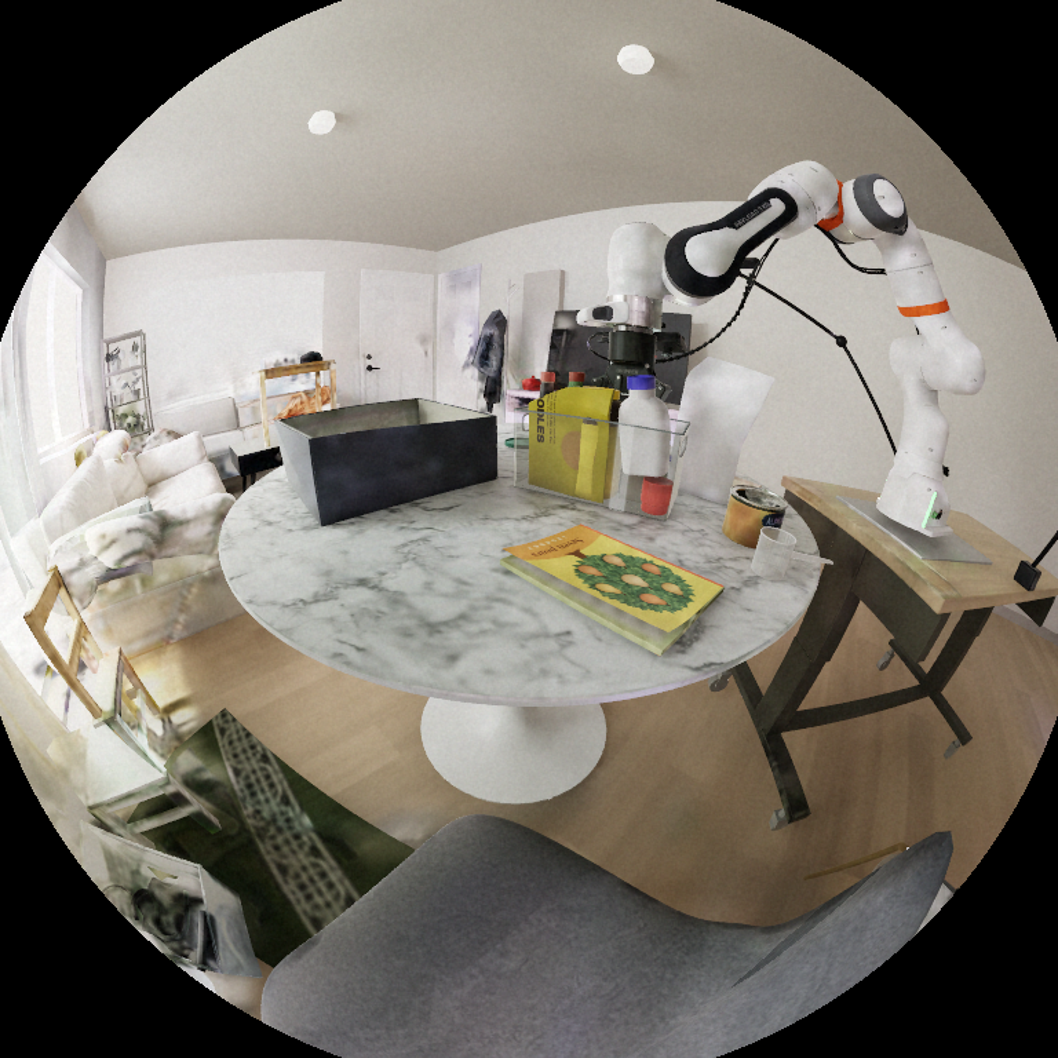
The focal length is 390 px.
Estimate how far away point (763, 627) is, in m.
0.305
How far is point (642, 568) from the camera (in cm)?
38.2
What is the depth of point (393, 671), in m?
0.251
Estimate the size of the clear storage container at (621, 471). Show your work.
Physical size ≈ 25.4 cm
Opposite edges: (514, 441), (681, 472)
Apparent size = √((681 − 514)² + (472 − 441)²) = 170 px
